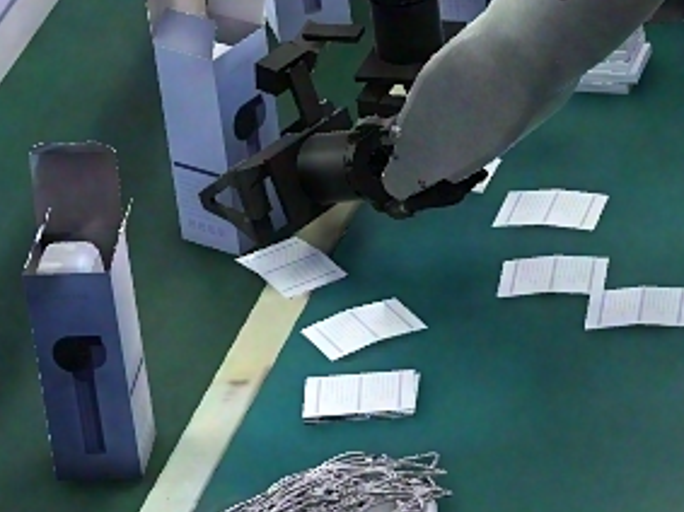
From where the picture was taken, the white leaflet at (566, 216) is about 3.90 meters away.
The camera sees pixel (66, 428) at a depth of 3.62 meters.
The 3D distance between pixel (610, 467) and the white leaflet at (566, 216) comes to 0.38 meters.
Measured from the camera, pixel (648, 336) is 3.73 meters away.
